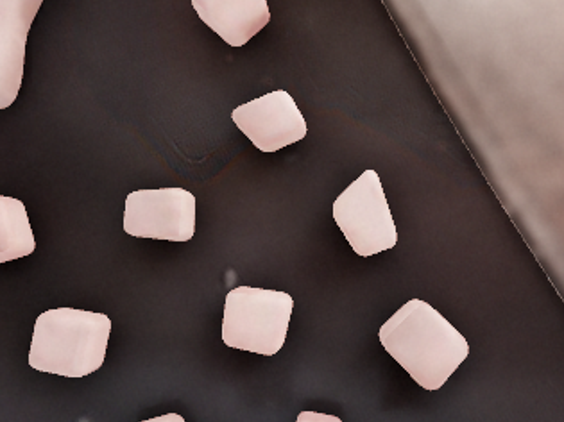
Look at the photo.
Point (260, 160) from point (242, 154), distance in centimetres? Answer in JSON.
=> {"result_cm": 0.5}
Give me the range from the camera to point (97, 90). (in centimetres) Answer in JSON.
=> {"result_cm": 12.5}
Please identify which of point (43, 360) and point (59, 83) is nearest the camera. Answer in JSON.
=> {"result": "point (43, 360)"}
